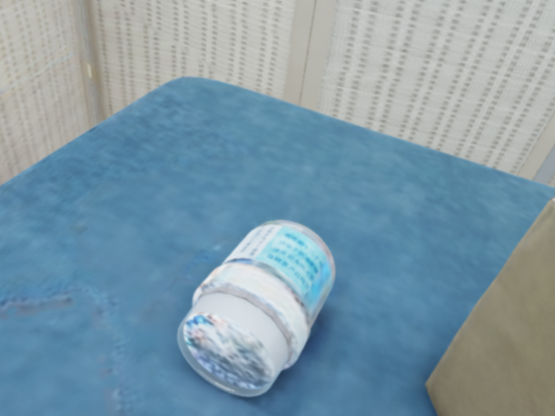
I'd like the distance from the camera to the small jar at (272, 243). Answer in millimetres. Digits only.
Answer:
252
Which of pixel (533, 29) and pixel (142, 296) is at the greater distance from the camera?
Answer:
pixel (533, 29)
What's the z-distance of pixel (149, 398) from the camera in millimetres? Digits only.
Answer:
242
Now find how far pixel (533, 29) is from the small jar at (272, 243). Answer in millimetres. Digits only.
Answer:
760
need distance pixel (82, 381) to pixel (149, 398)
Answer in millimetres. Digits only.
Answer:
38
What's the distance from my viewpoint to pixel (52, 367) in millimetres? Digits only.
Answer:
248
